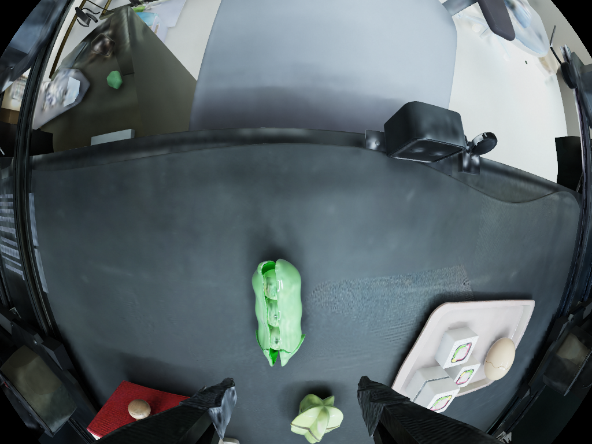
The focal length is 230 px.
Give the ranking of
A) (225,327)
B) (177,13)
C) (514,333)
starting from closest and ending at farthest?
(225,327) < (514,333) < (177,13)

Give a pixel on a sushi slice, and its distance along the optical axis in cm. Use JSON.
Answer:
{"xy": [457, 341], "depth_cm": 16.6}

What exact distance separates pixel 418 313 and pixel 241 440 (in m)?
0.281

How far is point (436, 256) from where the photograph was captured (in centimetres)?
17.6

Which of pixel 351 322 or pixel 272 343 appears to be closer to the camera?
pixel 272 343

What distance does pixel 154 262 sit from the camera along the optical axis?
0.547 feet

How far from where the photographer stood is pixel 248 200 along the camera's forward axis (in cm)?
16.3

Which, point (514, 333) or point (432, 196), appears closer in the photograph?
point (432, 196)

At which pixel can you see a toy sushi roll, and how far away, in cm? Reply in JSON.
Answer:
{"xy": [436, 398], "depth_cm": 15.1}

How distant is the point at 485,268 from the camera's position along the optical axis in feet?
0.596

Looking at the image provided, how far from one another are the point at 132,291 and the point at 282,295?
0.480 feet

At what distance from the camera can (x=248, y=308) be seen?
0.576 feet

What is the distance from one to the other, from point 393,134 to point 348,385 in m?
0.233

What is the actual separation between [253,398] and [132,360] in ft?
0.467

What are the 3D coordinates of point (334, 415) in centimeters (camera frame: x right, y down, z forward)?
(3.6, 18.0, 16.2)

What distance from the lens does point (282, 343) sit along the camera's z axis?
150 mm

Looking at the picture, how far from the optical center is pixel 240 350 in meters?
0.182

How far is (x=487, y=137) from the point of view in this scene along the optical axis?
126 millimetres

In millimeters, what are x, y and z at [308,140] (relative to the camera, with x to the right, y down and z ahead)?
(9, -58, 159)

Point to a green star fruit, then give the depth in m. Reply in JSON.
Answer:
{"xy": [318, 418], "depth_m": 0.158}
